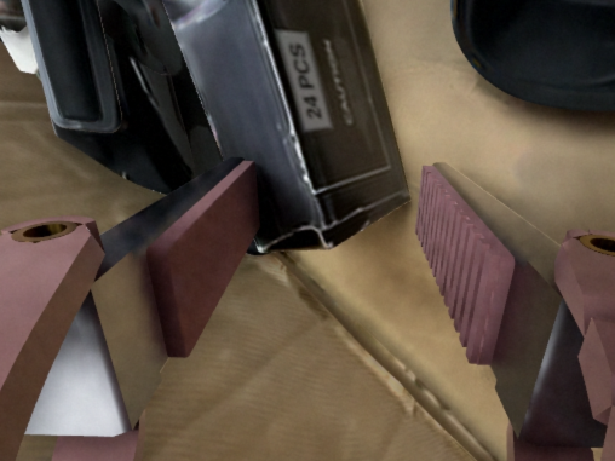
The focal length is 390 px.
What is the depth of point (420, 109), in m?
0.12
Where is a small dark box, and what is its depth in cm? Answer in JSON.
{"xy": [280, 103], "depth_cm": 9.2}
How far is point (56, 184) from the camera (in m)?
0.13
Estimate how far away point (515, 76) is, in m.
0.09
